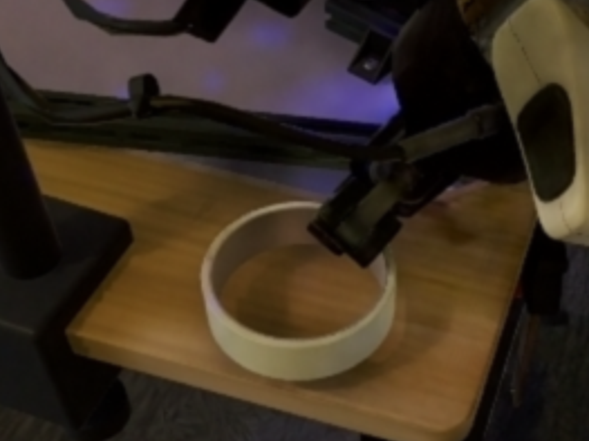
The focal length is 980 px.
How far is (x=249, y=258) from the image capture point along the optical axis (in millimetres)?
483

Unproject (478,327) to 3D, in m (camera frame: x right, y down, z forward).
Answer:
(0.088, 0.052, 0.464)

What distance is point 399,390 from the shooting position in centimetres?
44.2

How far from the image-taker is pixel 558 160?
27.4 centimetres

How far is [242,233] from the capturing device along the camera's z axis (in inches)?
18.43

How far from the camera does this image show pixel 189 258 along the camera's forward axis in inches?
19.89

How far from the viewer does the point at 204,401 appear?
4.521 ft

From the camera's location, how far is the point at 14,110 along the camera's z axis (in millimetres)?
548

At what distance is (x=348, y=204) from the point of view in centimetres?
37.0

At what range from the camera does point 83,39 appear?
0.621 metres
